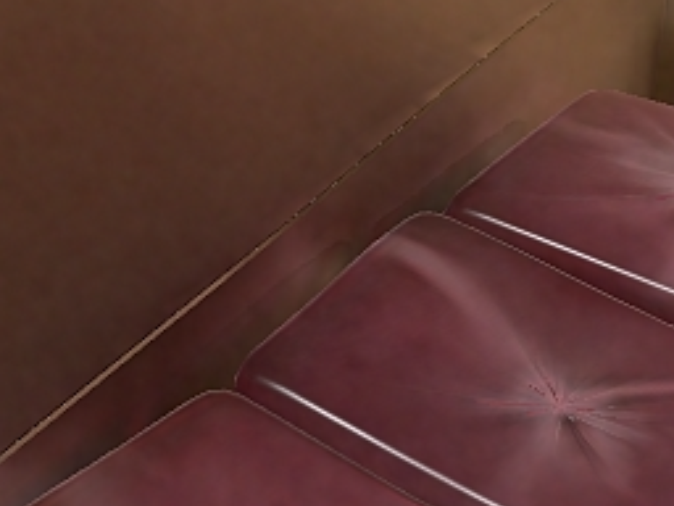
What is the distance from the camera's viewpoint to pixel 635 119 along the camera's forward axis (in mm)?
756

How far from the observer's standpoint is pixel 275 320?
0.71m

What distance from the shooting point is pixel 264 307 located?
70.0 cm

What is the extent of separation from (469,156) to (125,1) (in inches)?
6.51

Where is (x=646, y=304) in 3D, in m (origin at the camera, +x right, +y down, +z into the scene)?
(0.114, 0.019, 0.661)

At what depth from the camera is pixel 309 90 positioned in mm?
752

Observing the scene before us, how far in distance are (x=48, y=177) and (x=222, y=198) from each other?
66 mm

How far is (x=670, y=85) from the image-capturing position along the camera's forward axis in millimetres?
966

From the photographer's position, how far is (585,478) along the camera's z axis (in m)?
0.55

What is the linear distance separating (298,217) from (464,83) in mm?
122

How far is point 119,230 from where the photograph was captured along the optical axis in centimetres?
68.0

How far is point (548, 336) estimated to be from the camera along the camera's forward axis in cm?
62.1

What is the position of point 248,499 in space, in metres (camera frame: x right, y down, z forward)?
(-0.026, 0.072, 0.535)

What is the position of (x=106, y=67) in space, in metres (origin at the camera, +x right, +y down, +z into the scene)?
(-0.092, -0.074, 0.732)

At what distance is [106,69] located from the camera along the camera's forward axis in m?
0.73
